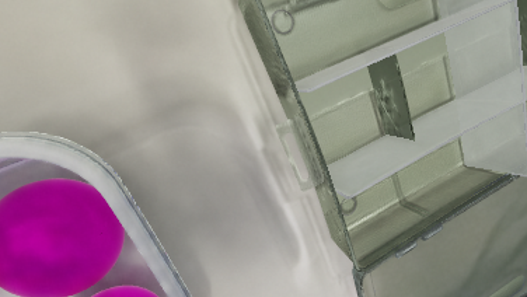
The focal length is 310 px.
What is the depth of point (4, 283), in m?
0.131
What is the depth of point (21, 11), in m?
0.156
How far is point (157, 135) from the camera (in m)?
0.189
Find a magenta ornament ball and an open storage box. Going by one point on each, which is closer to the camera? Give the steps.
Magenta ornament ball: at (62, 220), depth: about 13.4 cm
Open storage box: at (487, 58), depth: about 21.8 cm
Compare the depths: 13.4 < 21.8
Closer: magenta ornament ball
